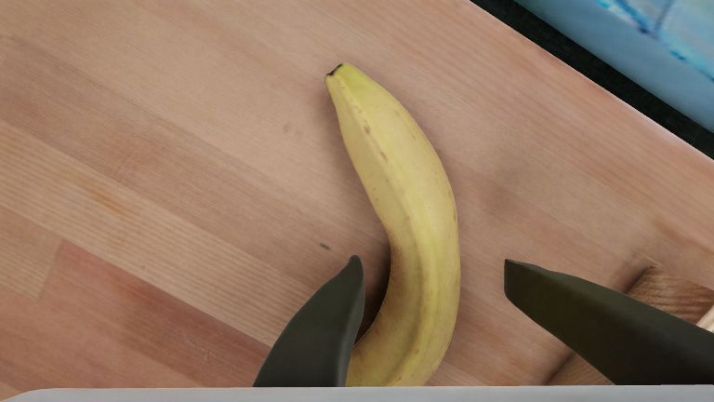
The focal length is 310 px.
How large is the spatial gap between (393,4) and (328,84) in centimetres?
5.9

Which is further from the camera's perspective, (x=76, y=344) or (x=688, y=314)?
(x=76, y=344)

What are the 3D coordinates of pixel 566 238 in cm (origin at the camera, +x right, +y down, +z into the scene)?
(11.7, 2.1, 17.2)

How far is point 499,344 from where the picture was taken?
0.597 ft

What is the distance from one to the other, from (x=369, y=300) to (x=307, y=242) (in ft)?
0.161

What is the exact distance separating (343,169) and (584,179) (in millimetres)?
130

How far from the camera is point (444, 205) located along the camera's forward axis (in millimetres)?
135

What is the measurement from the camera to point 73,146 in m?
0.166

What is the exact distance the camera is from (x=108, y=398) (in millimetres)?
49

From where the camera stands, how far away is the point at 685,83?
38.9 centimetres

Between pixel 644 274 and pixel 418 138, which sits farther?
pixel 644 274

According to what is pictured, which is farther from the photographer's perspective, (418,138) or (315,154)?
(315,154)

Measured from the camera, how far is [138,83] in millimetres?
161

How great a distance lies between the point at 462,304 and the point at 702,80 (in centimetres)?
45.2

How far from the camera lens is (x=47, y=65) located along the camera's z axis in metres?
0.160

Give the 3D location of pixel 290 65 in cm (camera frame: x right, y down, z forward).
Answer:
(-3.4, -6.9, 15.9)

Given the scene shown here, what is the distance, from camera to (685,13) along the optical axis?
0.317 metres
